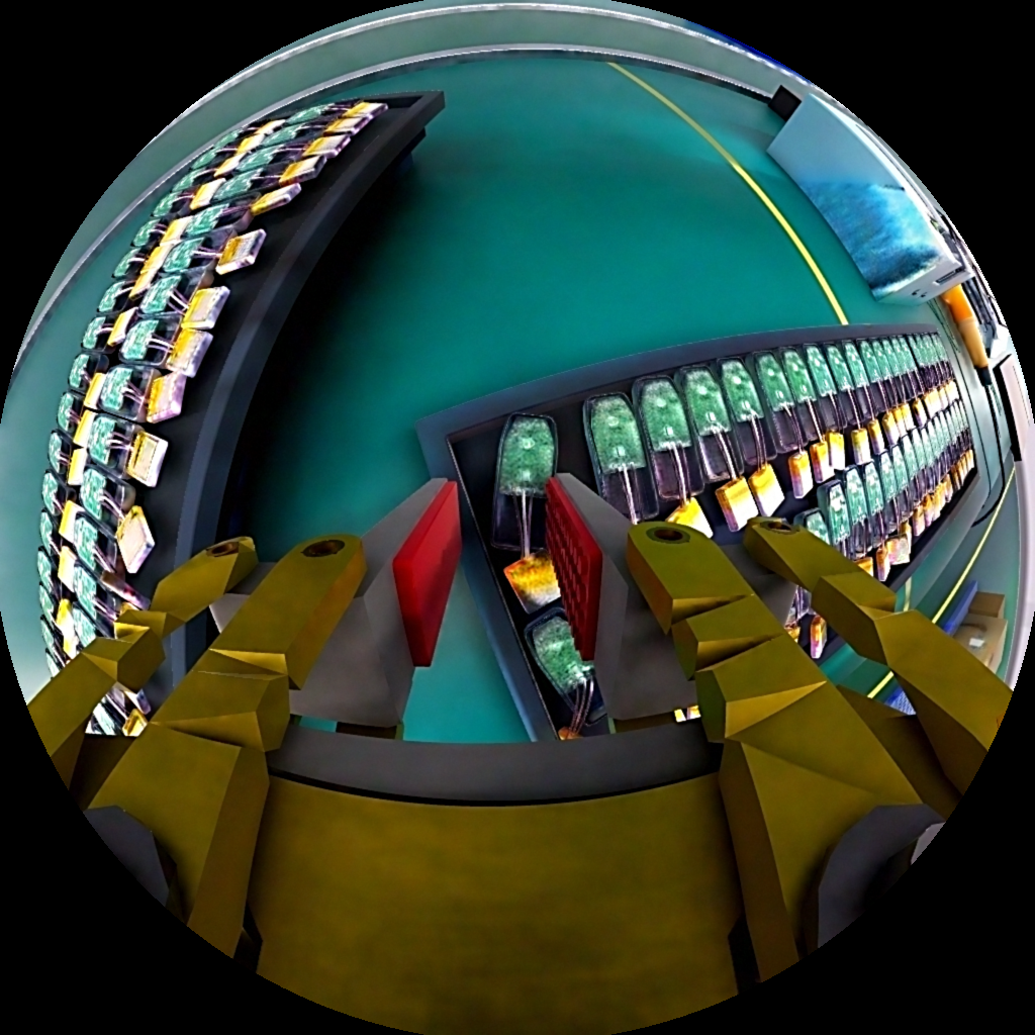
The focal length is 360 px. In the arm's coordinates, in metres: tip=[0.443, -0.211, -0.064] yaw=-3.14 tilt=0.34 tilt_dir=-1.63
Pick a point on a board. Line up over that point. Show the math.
Board: pixel (847, 385)
Where the gripper would land: (502, 517)
Error right in the picture ≈ 0.183 m
Error up in the picture ≈ 0.063 m
Picture right, in the arm's axes = (cos(yaw), sin(yaw)) = (cos(-3.14), sin(-3.14)) = (-1.000, -0.002)
Picture up, in the arm's axes = (-sin(yaw), cos(yaw)) = (0.002, -1.000)
Move = error right × picture right + error up × picture up = 0.183 × (-1.000, -0.002) + 0.063 × (0.002, -1.000) = (-0.183, -0.063) m
Goal = tip + move = (0.443, -0.211) + (-0.183, -0.063) = (0.260, -0.274) m
Length of the move = √((-0.183)² + (-0.063)²) = 0.194 m
Lined up already (within 0.02 m)? 0.194 ≥ 0.02, so no
